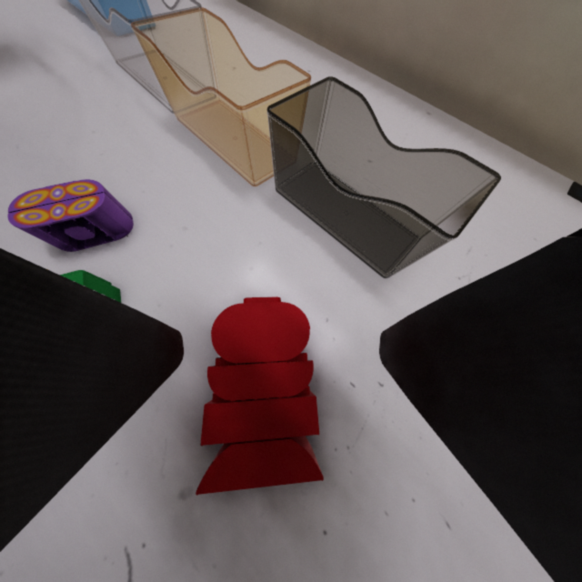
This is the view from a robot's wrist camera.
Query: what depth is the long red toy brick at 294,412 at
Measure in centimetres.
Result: 10.4 cm
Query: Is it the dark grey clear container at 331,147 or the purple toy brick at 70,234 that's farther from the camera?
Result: the dark grey clear container
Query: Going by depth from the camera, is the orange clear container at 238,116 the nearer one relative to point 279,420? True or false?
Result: false
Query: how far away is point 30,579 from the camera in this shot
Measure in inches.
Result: 3.8 in
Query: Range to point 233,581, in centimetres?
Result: 10.2 cm
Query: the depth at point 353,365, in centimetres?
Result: 14.6 cm
